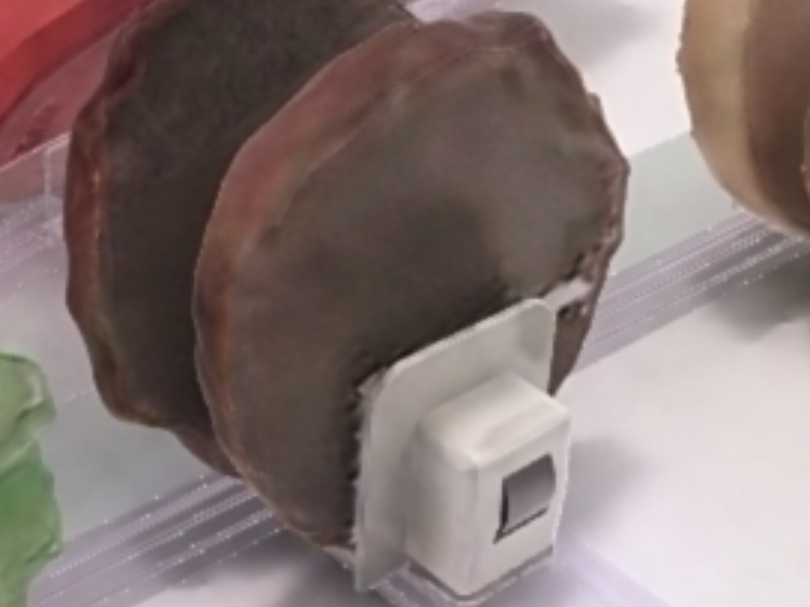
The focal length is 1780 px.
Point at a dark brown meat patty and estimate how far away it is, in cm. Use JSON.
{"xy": [333, 291], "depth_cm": 26.9}
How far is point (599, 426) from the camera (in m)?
0.35
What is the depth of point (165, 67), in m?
0.29
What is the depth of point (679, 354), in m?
0.37
